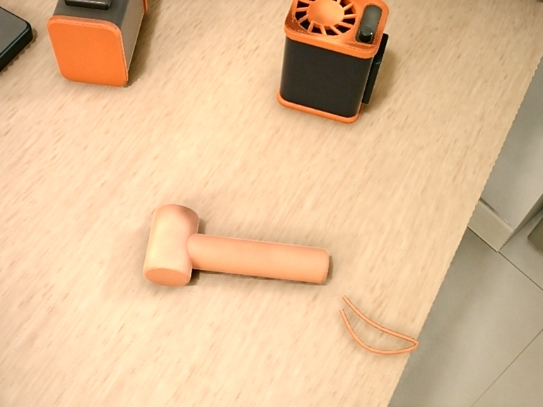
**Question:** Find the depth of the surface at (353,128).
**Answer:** 24.2 inches.

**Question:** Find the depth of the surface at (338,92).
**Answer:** 23.0 inches.

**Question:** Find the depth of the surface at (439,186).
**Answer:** 23.2 inches.

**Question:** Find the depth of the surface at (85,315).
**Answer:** 20.3 inches.

